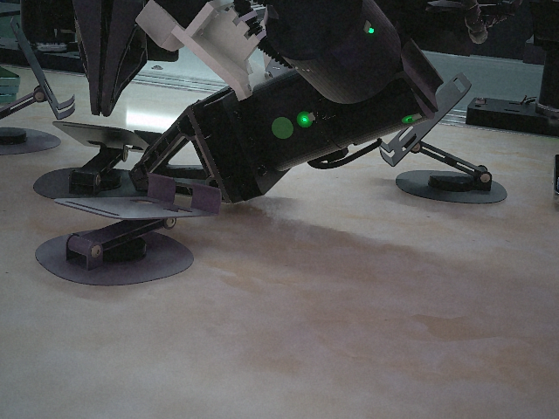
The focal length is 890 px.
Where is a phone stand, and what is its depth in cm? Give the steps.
Position in the image: (94, 252)
Edges: (36, 259), (220, 206)
Size in the image = √((220 − 36)² + (259 − 206)²) = 191 px
Actual size ≈ 10.9 cm
Distance = focal length × actual size ÷ size in the image = 890 × 10.9 ÷ 191 = 50.8 cm
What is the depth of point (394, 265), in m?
0.519
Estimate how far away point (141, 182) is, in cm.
61.0
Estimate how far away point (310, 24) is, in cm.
47.2
